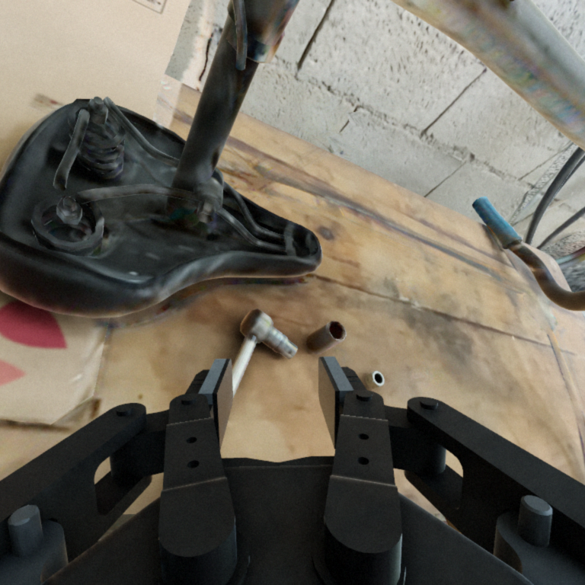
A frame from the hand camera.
**In the wrist camera image, does the gripper need to move up or down to point straight at the upside-down bicycle seen at x=97, y=190?
[1] down
[2] up**
[2] up

**In the wrist camera image, does the gripper need to move up or down to point straight at the surface at x=55, y=50?
[1] down
[2] up**
[2] up

**In the wrist camera image, does the gripper need to move up or down to point straight at the surface at x=97, y=218?
[1] up
[2] down**
[1] up

